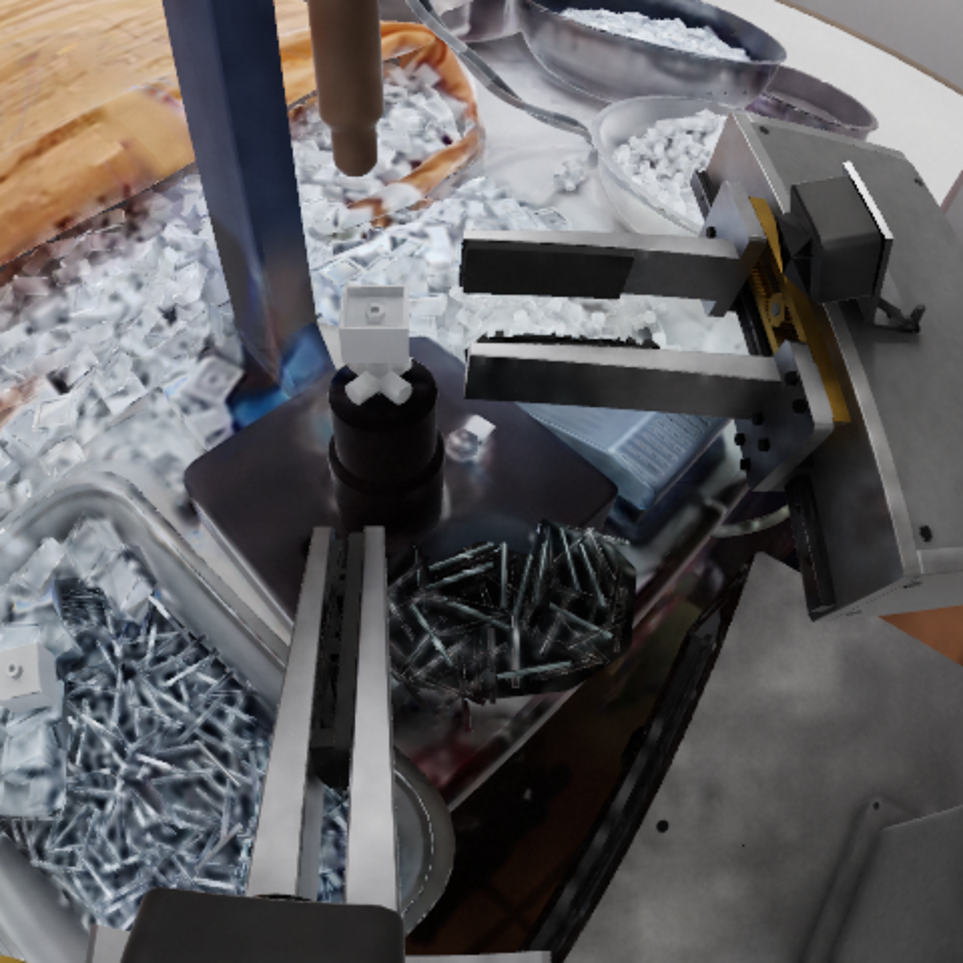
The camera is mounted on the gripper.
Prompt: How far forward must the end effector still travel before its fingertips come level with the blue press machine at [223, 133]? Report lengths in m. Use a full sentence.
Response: The gripper's remaining advance to be level with the blue press machine at [223, 133] is 0.129 m.

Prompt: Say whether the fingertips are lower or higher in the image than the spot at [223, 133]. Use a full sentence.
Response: In the image, the fingertips appear lower than the spot at [223, 133].

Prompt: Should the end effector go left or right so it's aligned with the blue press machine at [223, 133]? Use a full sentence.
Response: To bring the tool in line with the blue press machine at [223, 133], nudge it left.

